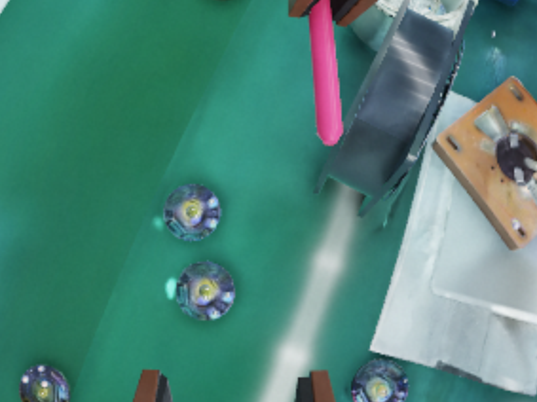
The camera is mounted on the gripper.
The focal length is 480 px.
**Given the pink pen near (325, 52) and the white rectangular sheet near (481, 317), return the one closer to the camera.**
The pink pen is nearer.

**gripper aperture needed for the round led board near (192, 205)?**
It measures about 1.6 inches.

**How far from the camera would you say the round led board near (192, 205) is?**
Roughly 13.2 inches from the viewpoint.

